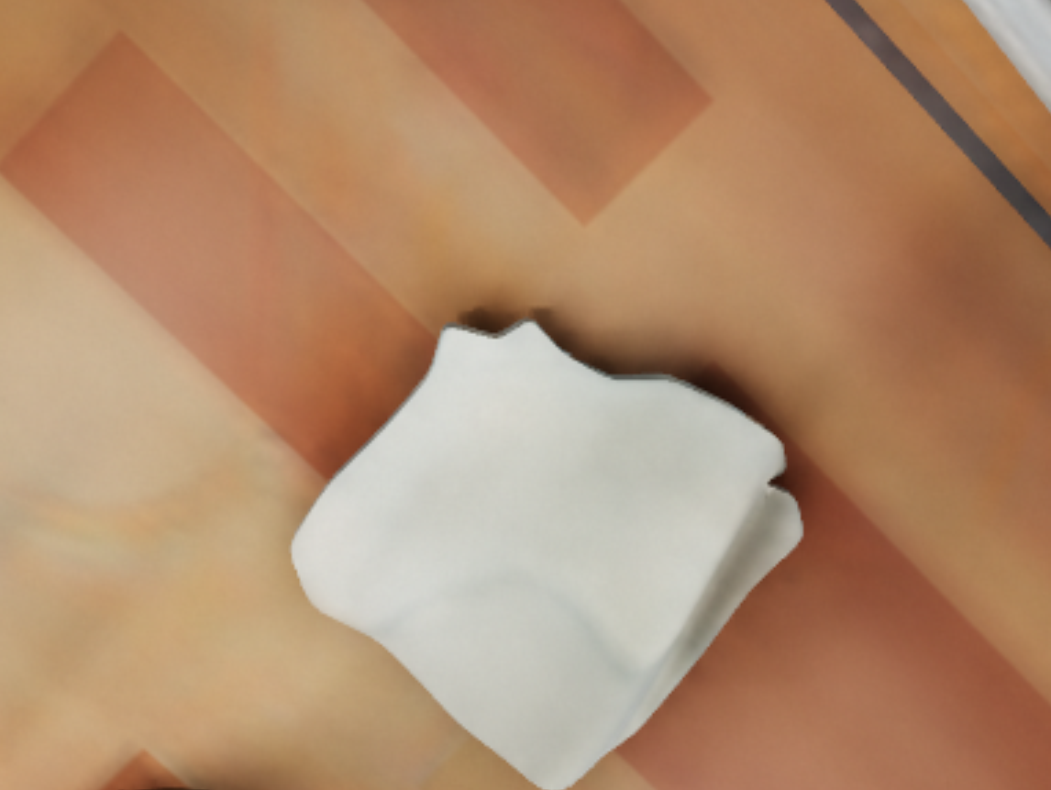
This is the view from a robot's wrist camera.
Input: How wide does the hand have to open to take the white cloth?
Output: Approximately 6.6 centimetres.
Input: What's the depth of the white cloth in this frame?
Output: Approximately 13.7 centimetres.
